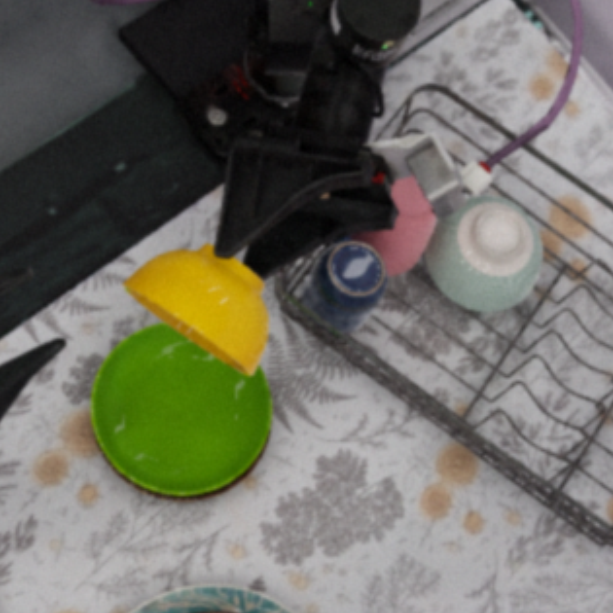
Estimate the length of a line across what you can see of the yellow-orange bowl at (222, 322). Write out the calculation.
Real size ≈ 9.7 cm
Edges: (151, 258), (268, 336)
Size in the image = √((268 - 151)² + (336 - 258)²) = 141 px
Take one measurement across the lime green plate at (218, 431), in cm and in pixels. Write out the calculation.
Real size ≈ 15.1 cm
Edges: (95, 378), (259, 453)
Size in the image = √((259 - 95)² + (453 - 378)²) = 180 px
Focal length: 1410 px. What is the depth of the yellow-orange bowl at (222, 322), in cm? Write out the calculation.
Depth = focal length · real size / size in the image = 1410 · 9.7 / 141 = 97.0 cm
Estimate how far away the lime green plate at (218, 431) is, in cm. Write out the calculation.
Depth = focal length · real size / size in the image = 1410 · 15.1 / 180 = 118.3 cm
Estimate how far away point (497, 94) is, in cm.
140.9
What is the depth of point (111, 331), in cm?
123.2
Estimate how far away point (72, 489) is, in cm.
118.2
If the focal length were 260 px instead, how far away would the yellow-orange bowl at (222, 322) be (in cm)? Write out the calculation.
Depth = focal length · real size / size in the image = 260 · 9.7 / 141 = 17.9 cm
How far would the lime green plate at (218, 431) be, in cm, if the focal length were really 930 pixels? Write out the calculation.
Depth = focal length · real size / size in the image = 930 · 15.1 / 180 = 78.0 cm
